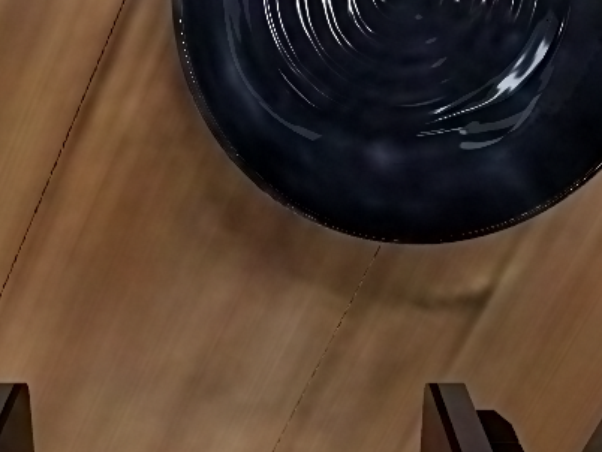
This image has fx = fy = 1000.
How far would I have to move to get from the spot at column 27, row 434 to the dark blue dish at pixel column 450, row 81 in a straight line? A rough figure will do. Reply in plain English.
Taking depth into account, the spot at column 27, row 434 and the dark blue dish at pixel column 450, row 81 are 30 centimetres apart.

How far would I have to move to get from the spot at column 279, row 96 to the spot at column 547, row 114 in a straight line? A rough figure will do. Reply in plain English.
Taking depth into account, the spot at column 279, row 96 and the spot at column 547, row 114 are 12 centimetres apart.

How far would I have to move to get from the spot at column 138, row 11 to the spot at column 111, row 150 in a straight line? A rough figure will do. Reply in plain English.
Taking depth into account, the spot at column 138, row 11 and the spot at column 111, row 150 are 6 centimetres apart.

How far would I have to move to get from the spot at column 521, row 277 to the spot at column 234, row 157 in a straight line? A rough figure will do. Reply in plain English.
Taking depth into account, the spot at column 521, row 277 and the spot at column 234, row 157 are 17 centimetres apart.

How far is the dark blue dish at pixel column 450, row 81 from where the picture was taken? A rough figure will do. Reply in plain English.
Seen from the camera, the dark blue dish at pixel column 450, row 81 lies at a depth of 44 centimetres.

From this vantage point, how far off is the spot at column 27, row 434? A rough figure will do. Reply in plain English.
The spot at column 27, row 434 has a depth from the camera of 19 centimetres.

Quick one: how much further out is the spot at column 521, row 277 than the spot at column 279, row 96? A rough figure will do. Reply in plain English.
Measured from the camera, the spot at column 521, row 277 sits behind the spot at column 279, row 96 by 7 centimetres.

